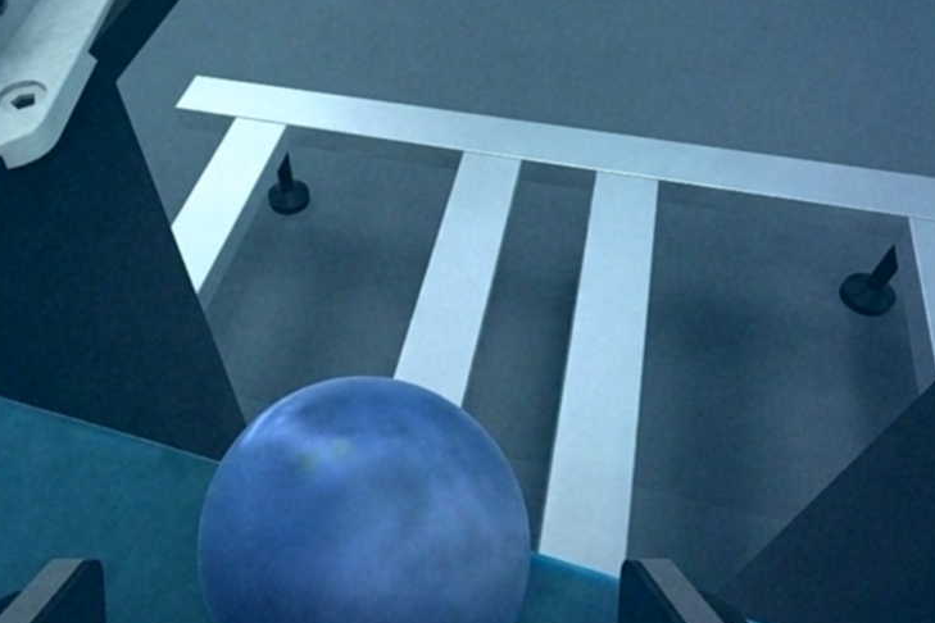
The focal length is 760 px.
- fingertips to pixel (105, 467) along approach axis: 6.2 cm
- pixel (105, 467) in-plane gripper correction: 6.6 cm left, 0.1 cm up
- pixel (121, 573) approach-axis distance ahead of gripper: 4.2 cm
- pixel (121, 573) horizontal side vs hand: left
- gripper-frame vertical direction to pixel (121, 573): down
